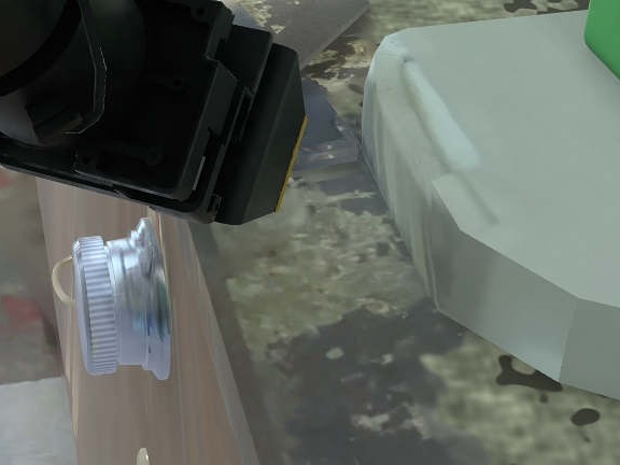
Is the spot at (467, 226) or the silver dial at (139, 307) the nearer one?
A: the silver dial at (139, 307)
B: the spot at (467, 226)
B
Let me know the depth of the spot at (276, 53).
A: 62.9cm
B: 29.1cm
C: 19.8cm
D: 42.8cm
D
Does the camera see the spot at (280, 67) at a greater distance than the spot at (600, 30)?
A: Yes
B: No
B
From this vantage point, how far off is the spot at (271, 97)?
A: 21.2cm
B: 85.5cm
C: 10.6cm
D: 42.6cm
D
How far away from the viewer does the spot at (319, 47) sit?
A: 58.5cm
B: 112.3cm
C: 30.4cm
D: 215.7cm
A
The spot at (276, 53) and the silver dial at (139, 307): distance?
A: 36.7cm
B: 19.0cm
B
